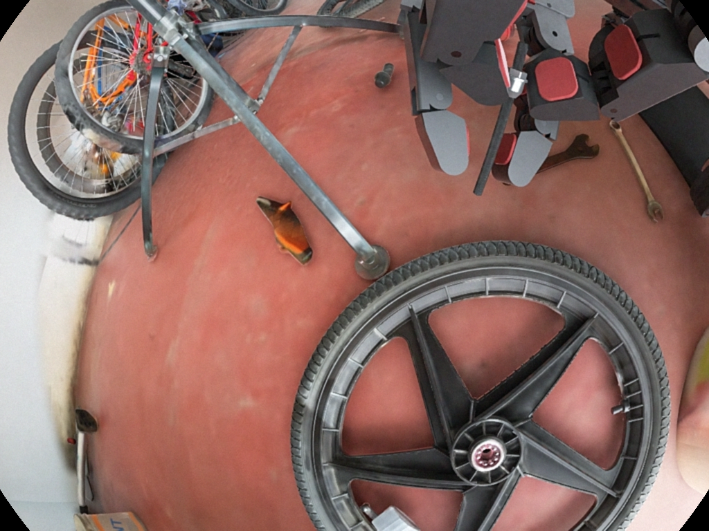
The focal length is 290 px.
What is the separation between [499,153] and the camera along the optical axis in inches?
8.91

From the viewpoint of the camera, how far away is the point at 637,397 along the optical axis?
18.8 centimetres

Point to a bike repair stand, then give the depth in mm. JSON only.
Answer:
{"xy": [176, 32], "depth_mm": 343}

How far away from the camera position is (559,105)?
0.459ft

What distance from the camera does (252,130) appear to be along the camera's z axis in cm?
37.6

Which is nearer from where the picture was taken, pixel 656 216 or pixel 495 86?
pixel 495 86

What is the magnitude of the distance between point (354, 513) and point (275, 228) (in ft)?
1.539

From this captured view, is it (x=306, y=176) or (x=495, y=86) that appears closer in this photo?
(x=495, y=86)

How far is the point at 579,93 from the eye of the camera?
0.123 m

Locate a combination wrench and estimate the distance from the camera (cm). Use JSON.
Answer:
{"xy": [652, 209], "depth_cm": 26.5}

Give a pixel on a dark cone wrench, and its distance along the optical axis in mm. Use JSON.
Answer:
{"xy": [586, 151], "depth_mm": 340}

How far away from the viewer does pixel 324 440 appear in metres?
0.315

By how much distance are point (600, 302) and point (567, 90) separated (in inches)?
9.36

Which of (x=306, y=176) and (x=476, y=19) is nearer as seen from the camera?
(x=476, y=19)

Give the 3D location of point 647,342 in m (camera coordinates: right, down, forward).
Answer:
(0.328, 0.086, 0.196)

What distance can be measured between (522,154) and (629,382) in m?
0.280

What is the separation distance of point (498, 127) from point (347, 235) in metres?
0.250

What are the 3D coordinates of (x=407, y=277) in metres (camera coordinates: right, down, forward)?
(0.063, 0.014, 0.341)

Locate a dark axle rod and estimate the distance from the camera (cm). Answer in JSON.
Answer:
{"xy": [502, 120], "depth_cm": 18.0}

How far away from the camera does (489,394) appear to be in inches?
10.82

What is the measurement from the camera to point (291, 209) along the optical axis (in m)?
0.510
